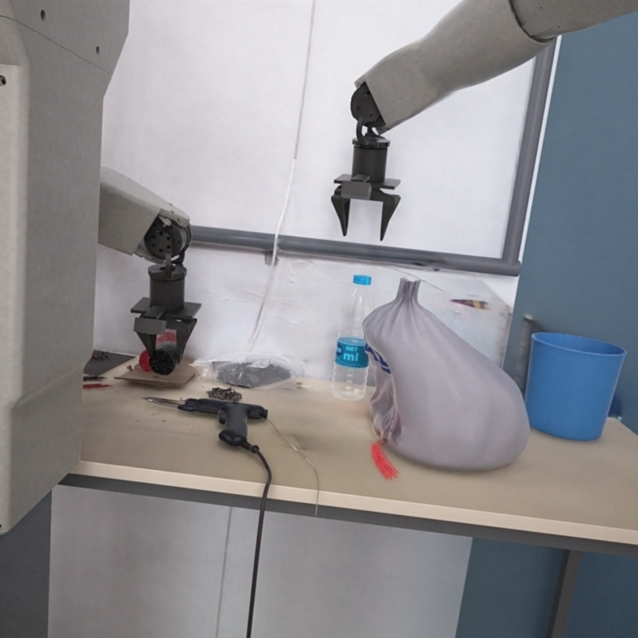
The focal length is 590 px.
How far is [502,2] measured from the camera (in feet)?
2.17

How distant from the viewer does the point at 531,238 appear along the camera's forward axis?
3.773ft

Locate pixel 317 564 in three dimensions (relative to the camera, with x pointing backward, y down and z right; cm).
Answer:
(-128.3, 53.3, -0.4)

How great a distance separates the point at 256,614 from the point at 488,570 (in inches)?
20.39

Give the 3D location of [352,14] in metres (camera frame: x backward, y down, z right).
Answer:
(-1.077, -0.553, 0.060)

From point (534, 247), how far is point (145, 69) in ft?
2.68

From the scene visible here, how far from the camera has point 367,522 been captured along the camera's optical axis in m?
0.76

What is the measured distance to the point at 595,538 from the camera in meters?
0.72

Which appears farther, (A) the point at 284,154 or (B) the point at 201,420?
(A) the point at 284,154

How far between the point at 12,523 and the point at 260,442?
1.224 feet

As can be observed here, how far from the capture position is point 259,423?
0.92 m

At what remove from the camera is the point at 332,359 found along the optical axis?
1197 mm

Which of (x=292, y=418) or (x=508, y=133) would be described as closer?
(x=292, y=418)

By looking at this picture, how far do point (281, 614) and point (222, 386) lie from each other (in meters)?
0.59

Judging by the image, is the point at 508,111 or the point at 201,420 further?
the point at 508,111

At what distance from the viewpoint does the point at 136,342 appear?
47.80 inches

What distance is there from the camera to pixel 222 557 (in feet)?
4.24
